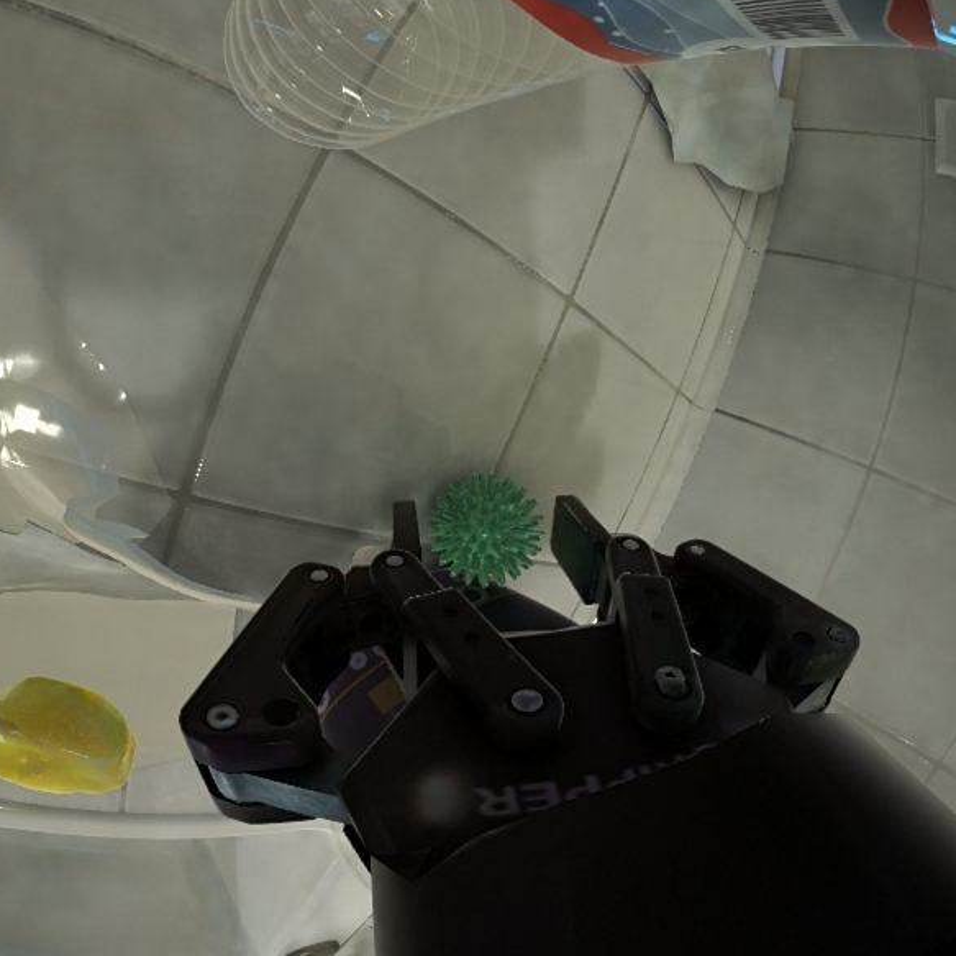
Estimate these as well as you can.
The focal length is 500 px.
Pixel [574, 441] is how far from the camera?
220 mm.
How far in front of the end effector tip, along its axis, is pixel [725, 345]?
99 mm.
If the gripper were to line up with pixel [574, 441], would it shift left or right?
Right.
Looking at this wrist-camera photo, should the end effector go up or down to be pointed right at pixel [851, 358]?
Up.
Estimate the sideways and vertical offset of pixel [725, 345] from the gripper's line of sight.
173 mm to the right and 56 mm up.
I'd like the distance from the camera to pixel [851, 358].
205 mm.
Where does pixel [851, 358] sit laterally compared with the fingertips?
216 mm to the right.
